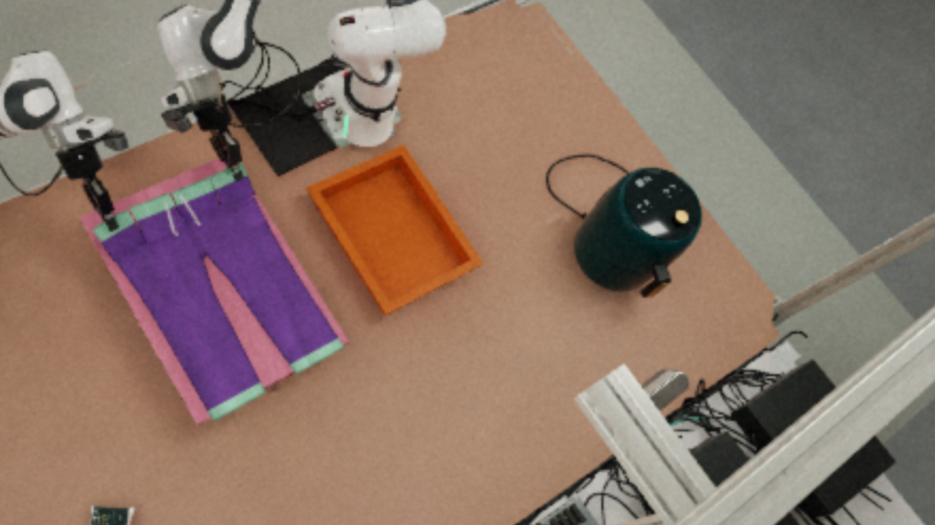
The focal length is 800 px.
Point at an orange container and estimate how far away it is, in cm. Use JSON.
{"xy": [387, 241], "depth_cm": 193.0}
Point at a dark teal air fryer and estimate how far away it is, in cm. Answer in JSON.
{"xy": [644, 224], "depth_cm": 177.4}
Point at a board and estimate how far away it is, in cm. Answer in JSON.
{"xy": [262, 356], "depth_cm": 169.3}
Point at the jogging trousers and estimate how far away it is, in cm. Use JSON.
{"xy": [243, 232], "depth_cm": 178.1}
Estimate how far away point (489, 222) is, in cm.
200.9
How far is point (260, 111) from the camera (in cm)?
199.0
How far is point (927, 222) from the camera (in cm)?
163.0
